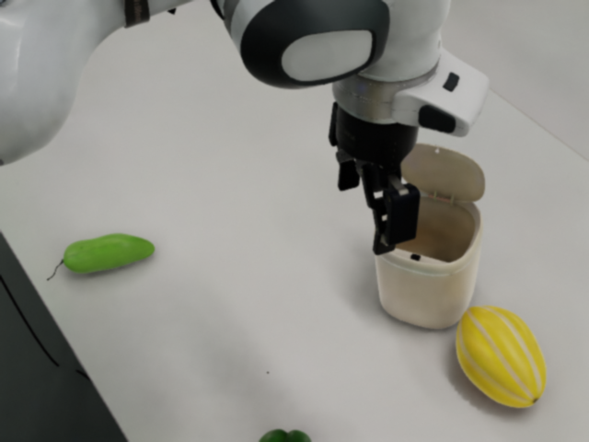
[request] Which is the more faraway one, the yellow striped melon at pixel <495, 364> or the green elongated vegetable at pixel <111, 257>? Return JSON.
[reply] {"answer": "green elongated vegetable"}
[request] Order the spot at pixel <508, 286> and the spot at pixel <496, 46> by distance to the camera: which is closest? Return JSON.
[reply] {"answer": "spot at pixel <508, 286>"}
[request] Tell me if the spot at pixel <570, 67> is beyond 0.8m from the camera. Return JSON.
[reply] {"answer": true}
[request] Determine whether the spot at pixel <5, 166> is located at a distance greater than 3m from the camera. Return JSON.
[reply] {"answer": false}
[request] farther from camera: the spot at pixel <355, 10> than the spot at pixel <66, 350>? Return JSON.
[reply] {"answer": false}
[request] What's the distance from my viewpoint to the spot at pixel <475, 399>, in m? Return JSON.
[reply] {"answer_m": 1.16}
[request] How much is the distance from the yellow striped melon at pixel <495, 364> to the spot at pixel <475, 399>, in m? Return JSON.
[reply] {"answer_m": 0.08}
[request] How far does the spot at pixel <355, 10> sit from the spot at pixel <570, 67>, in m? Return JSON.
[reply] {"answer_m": 1.01}
